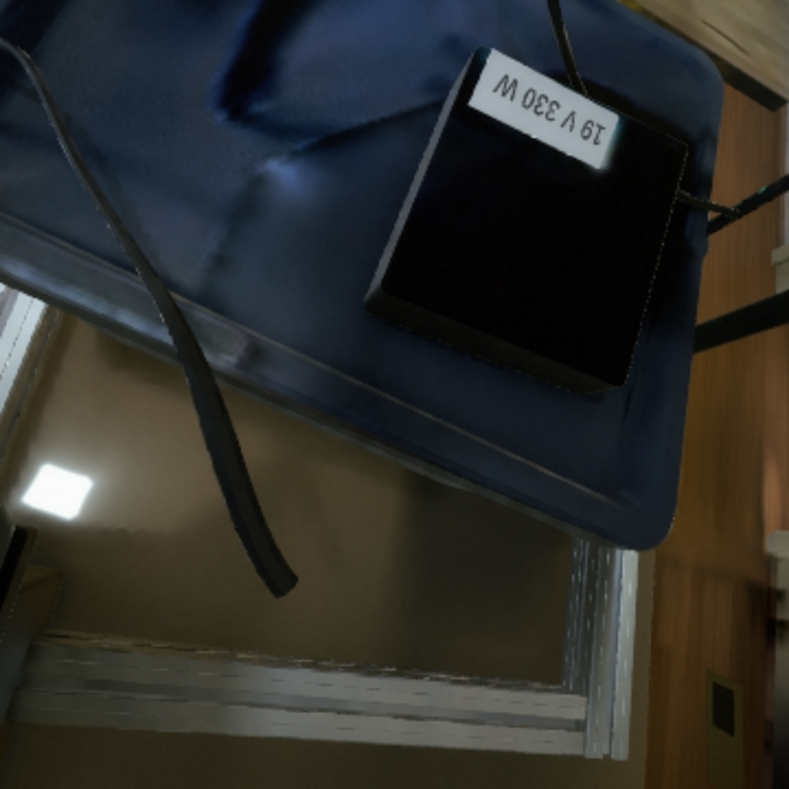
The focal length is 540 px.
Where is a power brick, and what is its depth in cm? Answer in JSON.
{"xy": [527, 242], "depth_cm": 23.8}
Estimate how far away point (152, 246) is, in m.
0.218
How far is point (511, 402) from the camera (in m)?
0.268
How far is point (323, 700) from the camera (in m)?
0.353
